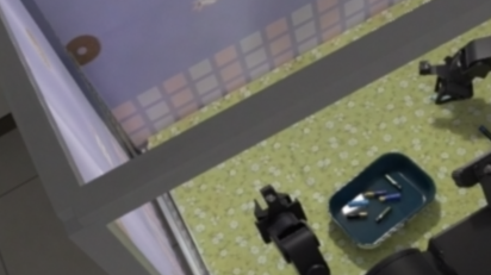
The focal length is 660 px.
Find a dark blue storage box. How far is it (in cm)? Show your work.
Location: (408, 175)
Edge pixels: (343, 229), (420, 166)
Size in the image = √((420 - 343)² + (229 - 166)²) = 99 px
True size ≈ 23.6 cm
Distance from the camera = focal length · true size / size in the image = 660 · 23.6 / 99 = 157.3 cm
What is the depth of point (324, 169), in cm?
168.7
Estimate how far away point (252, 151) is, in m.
1.757
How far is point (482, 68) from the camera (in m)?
1.470
